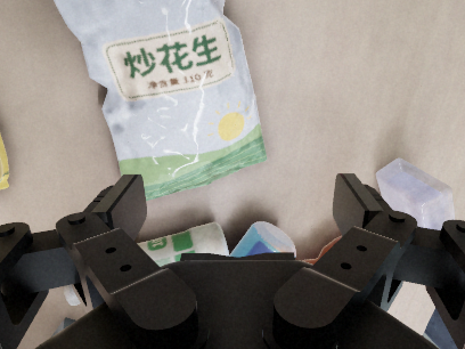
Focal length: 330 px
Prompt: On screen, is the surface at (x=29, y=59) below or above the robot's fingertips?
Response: Above

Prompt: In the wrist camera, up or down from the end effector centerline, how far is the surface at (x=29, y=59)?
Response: 2.0 inches up

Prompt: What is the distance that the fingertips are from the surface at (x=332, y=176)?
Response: 6.4 inches

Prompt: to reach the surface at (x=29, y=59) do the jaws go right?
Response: Nope

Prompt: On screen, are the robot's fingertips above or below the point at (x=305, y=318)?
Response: Above

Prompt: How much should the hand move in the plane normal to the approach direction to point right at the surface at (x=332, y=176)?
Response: 3.2 inches right, 2.0 inches down

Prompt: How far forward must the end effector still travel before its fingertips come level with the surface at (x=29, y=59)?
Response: 2.5 inches

